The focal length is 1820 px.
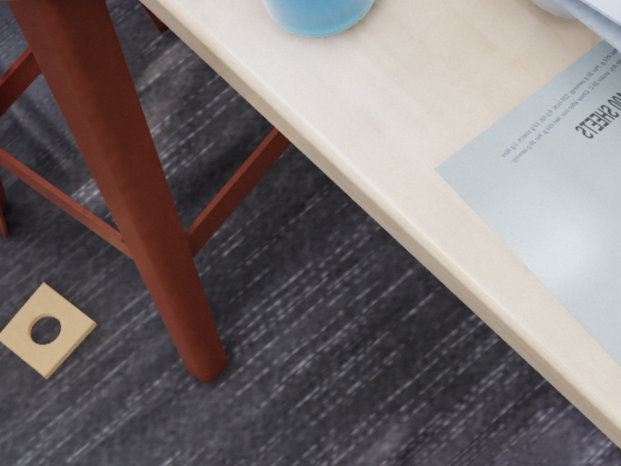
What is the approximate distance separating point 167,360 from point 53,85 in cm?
50.1

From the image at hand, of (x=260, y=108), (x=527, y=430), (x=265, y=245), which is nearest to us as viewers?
(x=260, y=108)

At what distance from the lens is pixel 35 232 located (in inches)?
83.80

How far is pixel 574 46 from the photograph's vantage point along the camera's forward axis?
37.75 inches

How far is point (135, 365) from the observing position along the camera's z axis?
2036 millimetres

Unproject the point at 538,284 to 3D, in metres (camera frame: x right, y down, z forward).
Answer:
(0.113, 0.026, 0.903)

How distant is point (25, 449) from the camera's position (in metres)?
2.013

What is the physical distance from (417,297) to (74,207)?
1.323 feet

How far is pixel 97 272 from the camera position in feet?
6.869

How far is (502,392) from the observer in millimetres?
1959

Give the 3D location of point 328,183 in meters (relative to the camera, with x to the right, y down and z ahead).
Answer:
(0.021, -0.057, 2.098)

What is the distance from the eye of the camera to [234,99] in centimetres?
216.5

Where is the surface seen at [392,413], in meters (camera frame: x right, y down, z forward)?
(0.089, 0.196, 1.967)

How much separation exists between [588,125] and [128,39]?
1351 mm

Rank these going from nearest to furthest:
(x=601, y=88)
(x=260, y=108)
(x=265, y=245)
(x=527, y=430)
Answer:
(x=601, y=88), (x=260, y=108), (x=527, y=430), (x=265, y=245)

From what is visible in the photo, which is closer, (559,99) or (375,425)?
(559,99)

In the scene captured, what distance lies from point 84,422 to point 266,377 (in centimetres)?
21.0

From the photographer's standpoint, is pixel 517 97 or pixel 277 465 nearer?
pixel 517 97

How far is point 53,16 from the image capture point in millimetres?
1510

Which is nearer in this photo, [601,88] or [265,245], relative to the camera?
[601,88]

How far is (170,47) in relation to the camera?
7.248 feet

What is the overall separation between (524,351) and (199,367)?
1100mm

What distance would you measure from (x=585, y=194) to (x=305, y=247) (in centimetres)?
115.8
